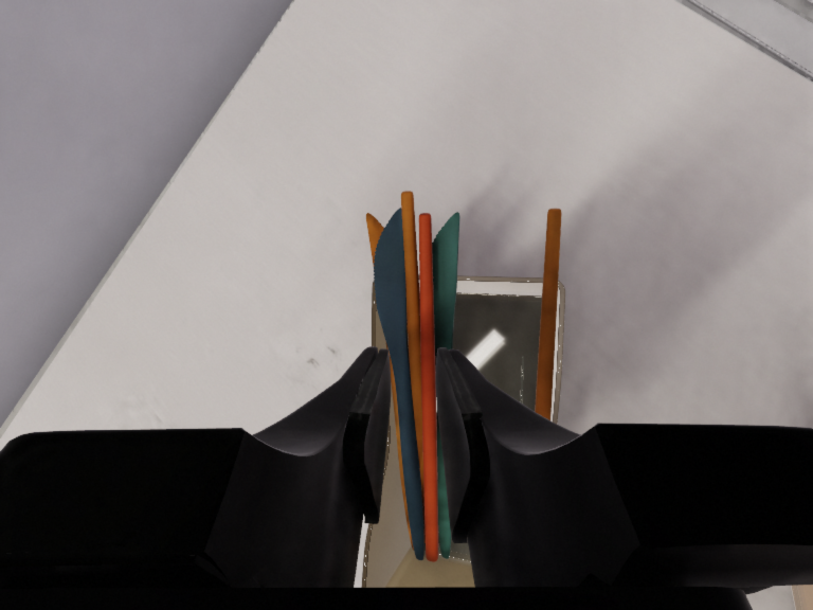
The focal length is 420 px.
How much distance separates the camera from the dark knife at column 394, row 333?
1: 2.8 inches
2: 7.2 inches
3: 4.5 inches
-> 2
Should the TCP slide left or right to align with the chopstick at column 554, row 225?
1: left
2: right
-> 2
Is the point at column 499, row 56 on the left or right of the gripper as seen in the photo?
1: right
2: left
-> 1
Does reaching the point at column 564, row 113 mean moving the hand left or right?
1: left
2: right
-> 2
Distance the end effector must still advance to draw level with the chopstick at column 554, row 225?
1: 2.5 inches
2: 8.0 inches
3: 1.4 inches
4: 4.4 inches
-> 3
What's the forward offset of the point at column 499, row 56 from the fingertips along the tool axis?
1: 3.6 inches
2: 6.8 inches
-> 2
